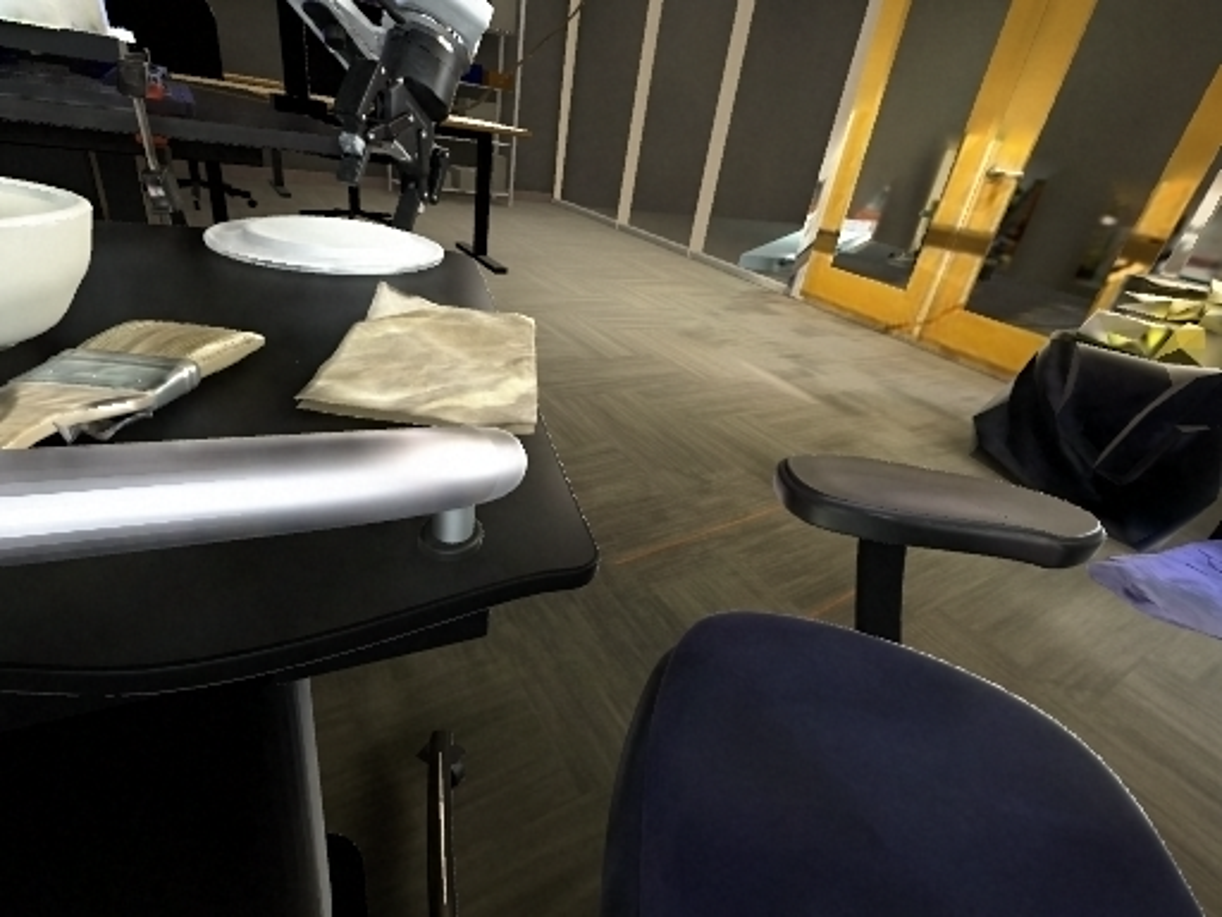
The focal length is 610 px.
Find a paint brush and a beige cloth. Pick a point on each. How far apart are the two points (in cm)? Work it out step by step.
Paint brush: at (106, 390), depth ~ 24.1 cm
Beige cloth: at (399, 340), depth ~ 34.7 cm
Offset in the image plane ~ 8.9 cm
Depth offset = 34.7 - 24.1 = 10.6 cm
Distance = sqrt(offset in the image plane**2 + depth offset**2) = sqrt(8.9**2 + 10.6**2) = 13.8 cm
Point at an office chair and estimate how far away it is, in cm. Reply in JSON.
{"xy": [800, 717], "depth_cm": 42.1}
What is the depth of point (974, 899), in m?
0.338
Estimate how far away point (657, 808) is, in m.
0.355
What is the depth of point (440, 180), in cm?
65.5
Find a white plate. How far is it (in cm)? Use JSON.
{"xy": [349, 244], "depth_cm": 50.6}
